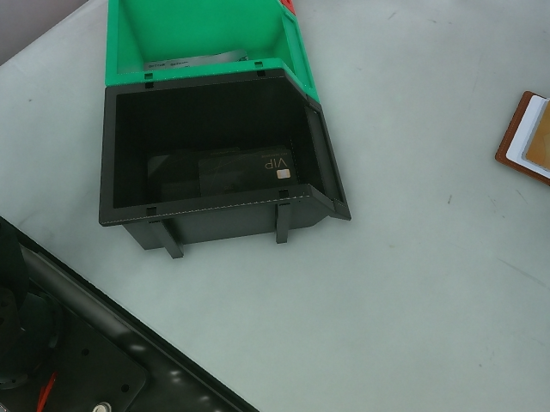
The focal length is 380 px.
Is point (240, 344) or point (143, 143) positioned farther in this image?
point (143, 143)

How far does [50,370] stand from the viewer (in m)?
0.273

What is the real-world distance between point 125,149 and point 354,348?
9.28 inches

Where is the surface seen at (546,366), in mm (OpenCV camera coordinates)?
(205, 121, 291)

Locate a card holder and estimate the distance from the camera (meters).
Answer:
(528, 118), 0.388 meters

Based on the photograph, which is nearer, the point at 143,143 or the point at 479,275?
the point at 479,275

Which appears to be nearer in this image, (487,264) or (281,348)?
(281,348)

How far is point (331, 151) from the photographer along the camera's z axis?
333 mm

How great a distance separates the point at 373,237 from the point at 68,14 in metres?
0.500

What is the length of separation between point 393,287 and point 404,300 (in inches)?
0.51

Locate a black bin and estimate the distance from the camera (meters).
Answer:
[293,122], 0.361 meters

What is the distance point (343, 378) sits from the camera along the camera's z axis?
285 millimetres

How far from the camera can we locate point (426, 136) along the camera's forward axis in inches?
15.11

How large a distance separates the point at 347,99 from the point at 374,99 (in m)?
0.028

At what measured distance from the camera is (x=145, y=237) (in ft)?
0.988

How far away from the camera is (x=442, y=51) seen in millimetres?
437

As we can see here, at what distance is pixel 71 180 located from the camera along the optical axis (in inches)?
14.06

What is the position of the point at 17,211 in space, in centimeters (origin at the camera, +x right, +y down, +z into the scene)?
(-22.9, 0.5, 34.2)

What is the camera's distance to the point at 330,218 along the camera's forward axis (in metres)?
0.343
